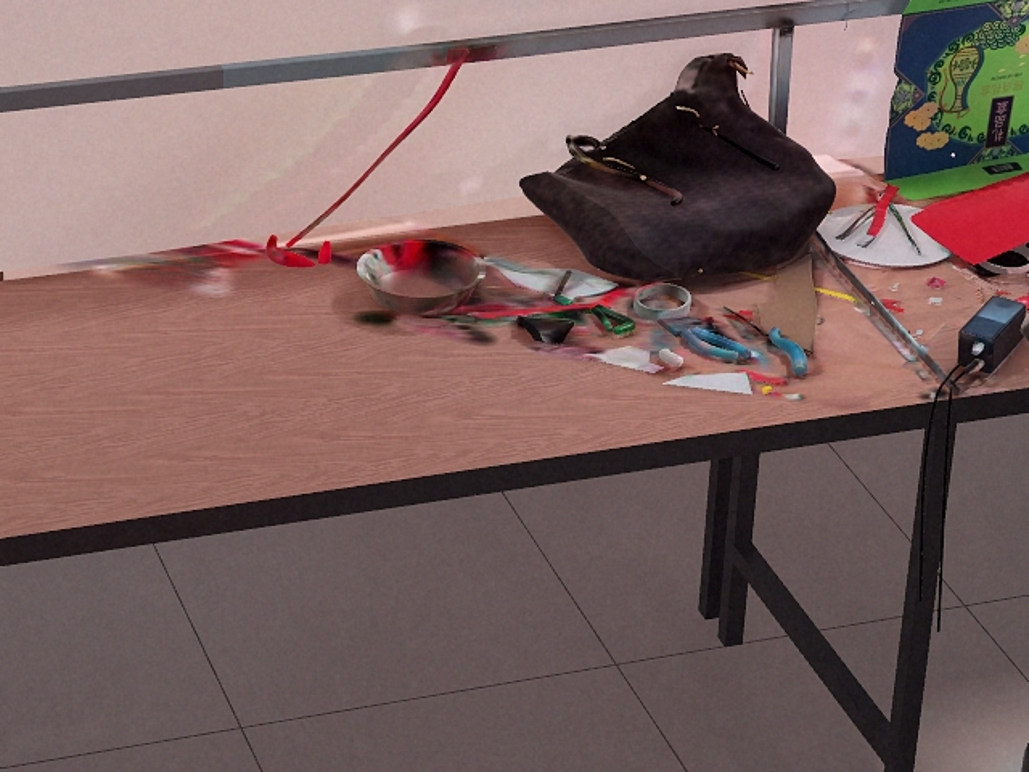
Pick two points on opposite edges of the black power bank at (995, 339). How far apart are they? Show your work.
True size ~ 7.1 cm
Edge pixels: (972, 316), (1009, 353)
Size in pixels = sqrt((1009 - 972)**2 + (353 - 316)**2) = 52 px
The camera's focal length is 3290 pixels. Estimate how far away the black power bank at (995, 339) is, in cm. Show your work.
Distance from the camera = focal length * true size / size in pixels = 3290 * 7.1 / 52 = 449.2 cm
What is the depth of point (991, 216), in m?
4.684
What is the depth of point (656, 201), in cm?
456.8
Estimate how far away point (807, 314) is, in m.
4.447
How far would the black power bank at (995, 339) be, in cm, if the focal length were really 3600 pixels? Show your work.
Distance from the camera = focal length * true size / size in pixels = 3600 * 7.1 / 52 = 491.5 cm
